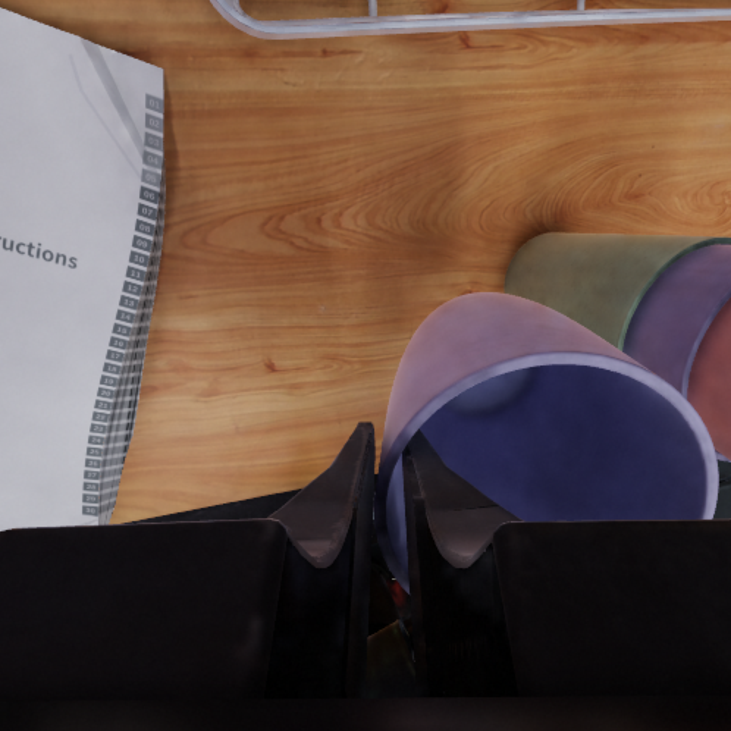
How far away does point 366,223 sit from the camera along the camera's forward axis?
1.048ft

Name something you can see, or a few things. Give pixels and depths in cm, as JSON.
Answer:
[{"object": "purple cup", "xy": [680, 289], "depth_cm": 21.4}]

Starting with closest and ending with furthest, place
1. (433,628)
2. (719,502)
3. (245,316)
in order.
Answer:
(433,628), (245,316), (719,502)

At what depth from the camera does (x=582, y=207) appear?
1.154 feet

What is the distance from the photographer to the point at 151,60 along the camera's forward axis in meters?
0.27

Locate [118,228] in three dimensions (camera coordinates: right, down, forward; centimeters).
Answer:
(-11.5, -6.4, 26.7)

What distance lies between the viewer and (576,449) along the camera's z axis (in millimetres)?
185

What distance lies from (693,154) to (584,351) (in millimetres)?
329

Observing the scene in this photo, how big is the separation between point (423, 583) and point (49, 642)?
5.8 cm

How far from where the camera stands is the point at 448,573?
0.06 meters

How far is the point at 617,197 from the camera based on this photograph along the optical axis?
1.167 ft

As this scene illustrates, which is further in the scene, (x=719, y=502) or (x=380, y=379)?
(x=719, y=502)

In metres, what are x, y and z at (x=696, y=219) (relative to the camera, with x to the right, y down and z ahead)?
(0.228, -0.100, 0.377)

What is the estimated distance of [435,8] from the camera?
11.48 inches

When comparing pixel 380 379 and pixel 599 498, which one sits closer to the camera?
pixel 599 498

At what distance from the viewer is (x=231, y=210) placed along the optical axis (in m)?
0.30

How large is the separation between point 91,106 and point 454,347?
210mm

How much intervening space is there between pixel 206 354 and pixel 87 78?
141mm
